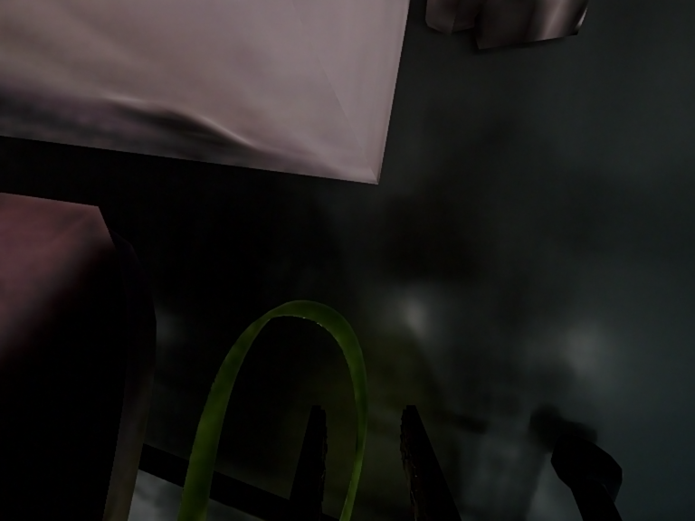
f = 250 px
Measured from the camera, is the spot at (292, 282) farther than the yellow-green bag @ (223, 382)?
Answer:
yes
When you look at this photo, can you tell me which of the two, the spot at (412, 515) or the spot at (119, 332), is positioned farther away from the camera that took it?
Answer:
the spot at (412, 515)
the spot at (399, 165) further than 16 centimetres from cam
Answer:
yes
